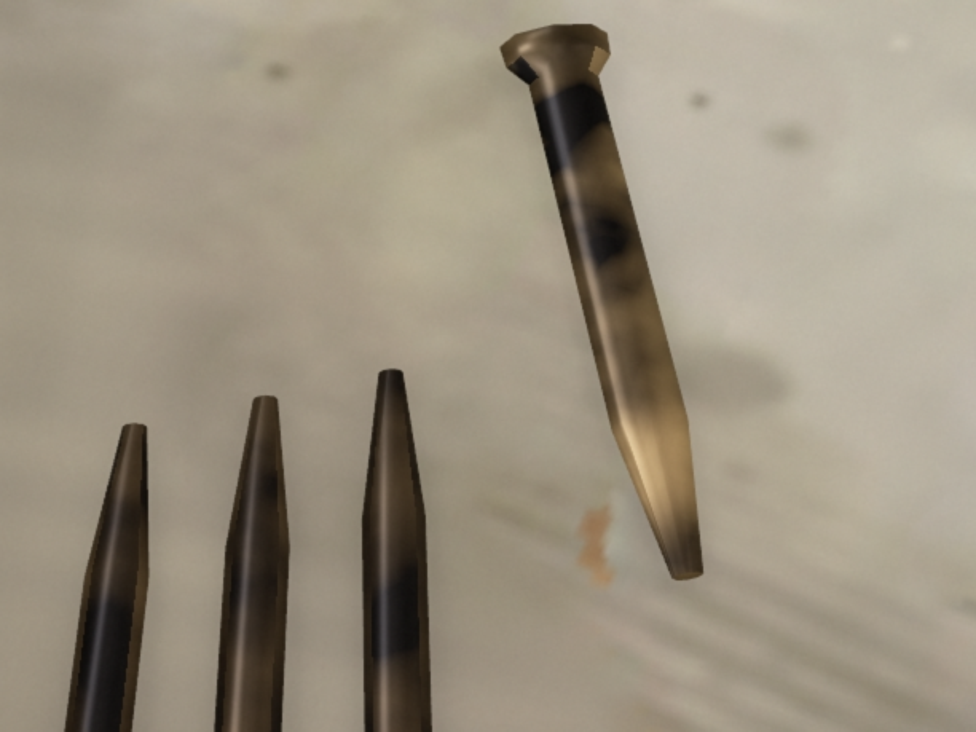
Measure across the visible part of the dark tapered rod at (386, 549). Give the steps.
Physical span: about 1.0 cm
Endpoints: (362, 550), (427, 549)
Span in the image = sqrt((427 - 362)^2 + (550 - 549)^2) = 65 px
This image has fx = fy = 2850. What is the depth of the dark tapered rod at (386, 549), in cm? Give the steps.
Distance from the camera = focal length * physical span / span in the image = 2850 * 1.0 / 65 = 43.8 cm
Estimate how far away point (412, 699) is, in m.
0.422
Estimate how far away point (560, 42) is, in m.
0.501
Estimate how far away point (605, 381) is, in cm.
46.1
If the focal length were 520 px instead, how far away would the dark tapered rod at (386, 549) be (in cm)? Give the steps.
Distance from the camera = focal length * physical span / span in the image = 520 * 1.0 / 65 = 8.0 cm
